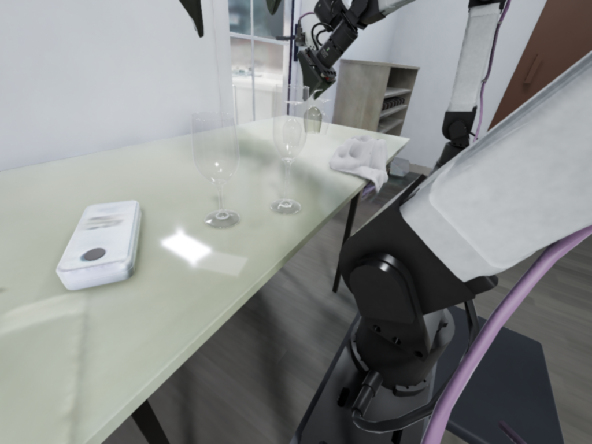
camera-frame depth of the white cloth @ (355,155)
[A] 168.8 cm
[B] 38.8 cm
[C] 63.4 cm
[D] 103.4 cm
C
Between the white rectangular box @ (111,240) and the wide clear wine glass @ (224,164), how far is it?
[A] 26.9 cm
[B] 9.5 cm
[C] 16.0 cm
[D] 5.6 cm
C
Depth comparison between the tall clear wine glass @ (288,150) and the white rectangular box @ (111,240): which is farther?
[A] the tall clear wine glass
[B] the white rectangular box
A
